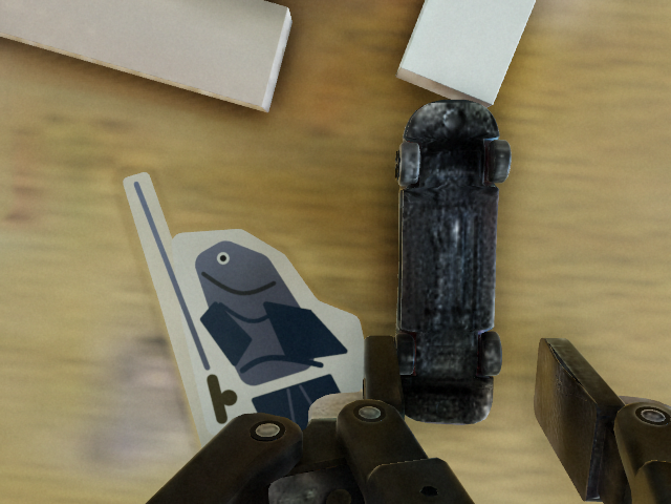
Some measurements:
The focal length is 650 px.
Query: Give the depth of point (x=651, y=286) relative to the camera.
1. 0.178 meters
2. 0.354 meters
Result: 1
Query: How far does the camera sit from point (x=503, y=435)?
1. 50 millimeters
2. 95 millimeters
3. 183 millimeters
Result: 3
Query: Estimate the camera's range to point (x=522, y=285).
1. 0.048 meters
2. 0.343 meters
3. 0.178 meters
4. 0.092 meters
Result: 3
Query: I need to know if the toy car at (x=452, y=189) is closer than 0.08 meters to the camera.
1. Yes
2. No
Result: 2
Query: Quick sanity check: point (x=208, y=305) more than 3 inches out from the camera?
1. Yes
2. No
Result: 1
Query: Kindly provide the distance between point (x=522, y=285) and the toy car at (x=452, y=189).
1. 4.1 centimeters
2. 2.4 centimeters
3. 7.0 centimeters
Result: 1
